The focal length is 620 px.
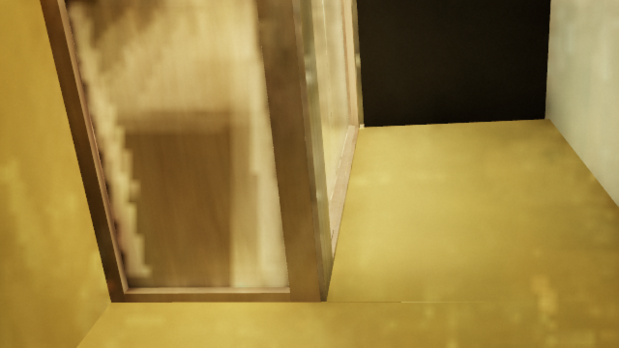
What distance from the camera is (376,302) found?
104.2cm

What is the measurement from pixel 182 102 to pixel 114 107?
0.374 feet

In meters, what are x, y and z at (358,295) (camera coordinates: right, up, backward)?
(0.084, -0.208, -1.066)

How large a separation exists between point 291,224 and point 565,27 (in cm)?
107.7

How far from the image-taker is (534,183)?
4.734ft

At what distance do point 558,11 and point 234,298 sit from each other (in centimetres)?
124.4

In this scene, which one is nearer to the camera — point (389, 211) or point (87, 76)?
point (87, 76)

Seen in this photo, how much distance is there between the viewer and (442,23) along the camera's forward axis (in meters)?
1.836

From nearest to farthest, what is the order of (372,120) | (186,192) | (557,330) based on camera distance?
(557,330) < (186,192) < (372,120)

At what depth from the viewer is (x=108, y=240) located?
1.067 metres

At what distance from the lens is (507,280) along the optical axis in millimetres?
1067

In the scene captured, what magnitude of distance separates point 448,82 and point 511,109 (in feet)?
0.690

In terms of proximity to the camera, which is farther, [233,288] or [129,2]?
[233,288]

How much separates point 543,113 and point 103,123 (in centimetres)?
137.5

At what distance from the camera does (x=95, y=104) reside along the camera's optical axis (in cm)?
100.0

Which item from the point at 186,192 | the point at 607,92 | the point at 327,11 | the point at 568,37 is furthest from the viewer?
the point at 568,37

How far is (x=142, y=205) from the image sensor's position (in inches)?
41.56

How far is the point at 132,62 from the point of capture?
965mm

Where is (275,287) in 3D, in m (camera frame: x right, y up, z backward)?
(-0.060, -0.197, -1.078)

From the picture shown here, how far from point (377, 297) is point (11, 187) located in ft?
1.948

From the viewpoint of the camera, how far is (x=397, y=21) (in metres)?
1.851

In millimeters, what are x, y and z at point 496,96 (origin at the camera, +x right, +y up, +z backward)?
(570, 237, -1894)
